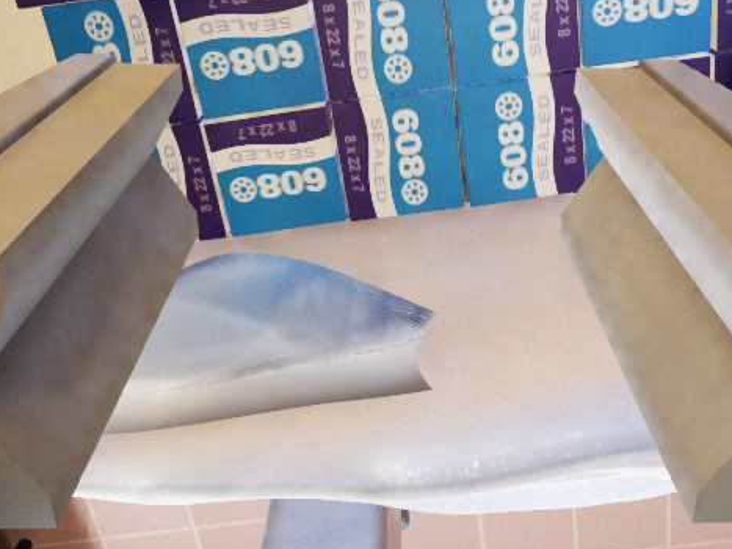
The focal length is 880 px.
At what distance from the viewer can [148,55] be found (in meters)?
0.254

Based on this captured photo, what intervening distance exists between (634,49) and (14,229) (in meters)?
0.221

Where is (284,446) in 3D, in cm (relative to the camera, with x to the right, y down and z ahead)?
(-1.6, 3.3, 17.0)

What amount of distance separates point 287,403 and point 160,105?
0.314 ft

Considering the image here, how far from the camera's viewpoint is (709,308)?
0.233 ft

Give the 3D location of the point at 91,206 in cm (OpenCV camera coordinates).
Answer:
(-2.3, -0.6, 7.5)

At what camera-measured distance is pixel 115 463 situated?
0.563 ft

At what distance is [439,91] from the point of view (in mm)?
255

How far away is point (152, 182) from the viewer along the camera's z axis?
0.344 feet

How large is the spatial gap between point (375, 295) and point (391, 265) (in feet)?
0.239

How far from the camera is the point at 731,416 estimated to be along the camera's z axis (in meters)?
0.062

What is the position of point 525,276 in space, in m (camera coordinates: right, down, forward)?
(0.041, 0.001, 0.220)

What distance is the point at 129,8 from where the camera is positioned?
249 mm

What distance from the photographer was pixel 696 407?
0.217ft

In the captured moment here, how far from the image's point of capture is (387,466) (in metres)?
0.164
